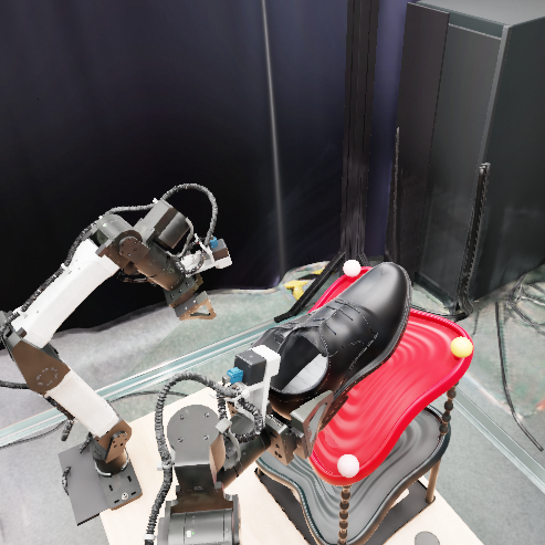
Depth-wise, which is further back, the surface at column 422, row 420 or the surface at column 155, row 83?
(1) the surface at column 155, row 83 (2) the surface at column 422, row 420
1
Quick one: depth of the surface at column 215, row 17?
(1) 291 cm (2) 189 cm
2
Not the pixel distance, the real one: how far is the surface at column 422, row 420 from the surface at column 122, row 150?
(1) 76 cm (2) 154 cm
2
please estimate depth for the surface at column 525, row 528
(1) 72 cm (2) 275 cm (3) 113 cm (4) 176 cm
4
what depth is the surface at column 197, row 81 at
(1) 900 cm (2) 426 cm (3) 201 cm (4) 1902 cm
3
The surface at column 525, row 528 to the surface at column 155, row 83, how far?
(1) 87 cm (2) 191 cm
2
